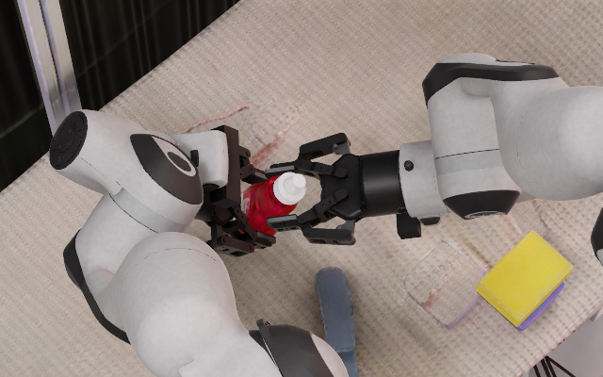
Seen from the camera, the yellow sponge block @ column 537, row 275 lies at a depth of 2.3 m.
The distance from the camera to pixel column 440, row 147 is 2.1 m.
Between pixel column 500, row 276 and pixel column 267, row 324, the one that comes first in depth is pixel column 267, row 324.
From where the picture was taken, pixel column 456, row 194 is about 2.1 m away.
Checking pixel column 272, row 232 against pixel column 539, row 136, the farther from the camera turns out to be pixel column 272, row 232.
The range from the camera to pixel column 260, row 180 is 2.3 m.
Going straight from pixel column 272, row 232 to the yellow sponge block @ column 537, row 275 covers 0.3 m.
